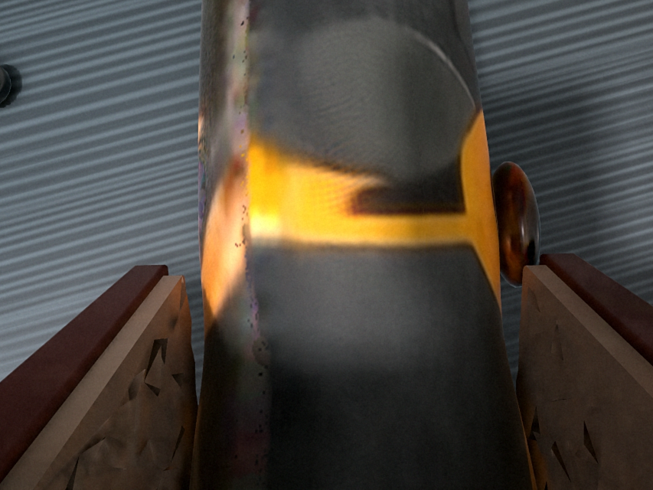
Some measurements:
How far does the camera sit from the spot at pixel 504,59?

14.0 centimeters

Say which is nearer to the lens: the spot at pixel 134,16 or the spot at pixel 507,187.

the spot at pixel 507,187

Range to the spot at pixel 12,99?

14.0 centimeters

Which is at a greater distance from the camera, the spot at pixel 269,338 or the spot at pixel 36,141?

the spot at pixel 36,141

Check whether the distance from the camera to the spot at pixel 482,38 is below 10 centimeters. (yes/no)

no

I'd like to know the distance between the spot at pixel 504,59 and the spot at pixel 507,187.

8.0 centimeters

